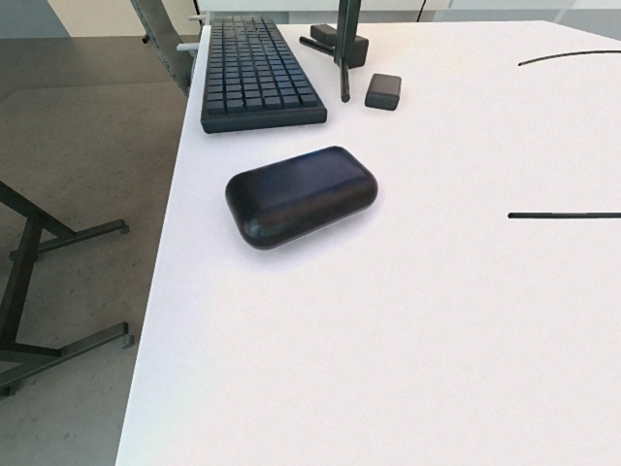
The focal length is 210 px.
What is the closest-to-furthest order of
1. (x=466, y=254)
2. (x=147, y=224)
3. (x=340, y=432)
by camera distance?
(x=340, y=432) → (x=466, y=254) → (x=147, y=224)

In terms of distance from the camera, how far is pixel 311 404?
9.5cm

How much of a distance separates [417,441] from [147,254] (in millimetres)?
1229

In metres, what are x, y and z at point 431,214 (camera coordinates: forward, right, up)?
(0.164, 0.093, 0.015)

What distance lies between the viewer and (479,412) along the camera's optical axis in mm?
95

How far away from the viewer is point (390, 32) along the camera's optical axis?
494 millimetres

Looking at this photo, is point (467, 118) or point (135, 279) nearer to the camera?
point (467, 118)

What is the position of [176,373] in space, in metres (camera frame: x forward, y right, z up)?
(0.100, -0.063, -0.066)

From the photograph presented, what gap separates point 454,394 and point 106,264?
4.354 feet

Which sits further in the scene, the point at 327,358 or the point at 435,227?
the point at 435,227

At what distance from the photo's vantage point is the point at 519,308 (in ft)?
0.403

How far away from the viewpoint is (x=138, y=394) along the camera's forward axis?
9.5cm

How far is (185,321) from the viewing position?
0.113 meters

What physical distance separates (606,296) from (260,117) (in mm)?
290

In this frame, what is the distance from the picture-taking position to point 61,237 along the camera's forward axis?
941 mm

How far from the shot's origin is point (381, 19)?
0.947 m

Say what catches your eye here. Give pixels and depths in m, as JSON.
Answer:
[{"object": "black rounded box", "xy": [260, 201], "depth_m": 0.121}, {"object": "keyboard", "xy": [256, 63], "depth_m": 0.281}]

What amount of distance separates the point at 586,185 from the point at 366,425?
272 mm
